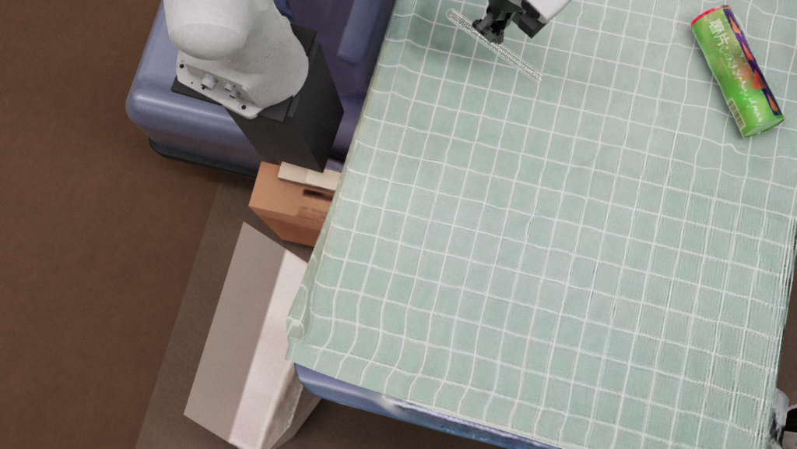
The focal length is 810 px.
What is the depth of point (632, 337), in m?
1.238
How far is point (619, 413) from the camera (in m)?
1.214
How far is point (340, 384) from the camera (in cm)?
125.4
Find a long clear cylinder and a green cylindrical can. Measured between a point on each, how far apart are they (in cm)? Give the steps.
Long clear cylinder: pixel (510, 58), depth ≈ 133.1 cm
Green cylindrical can: pixel (738, 79), depth ≈ 125.6 cm
Offset across the image ≈ 34.6 cm
Depth offset = 133.1 - 125.6 = 7.5 cm
Distance = √(offset across the image² + depth offset²) = √(34.6² + 7.5²) = 35.4 cm
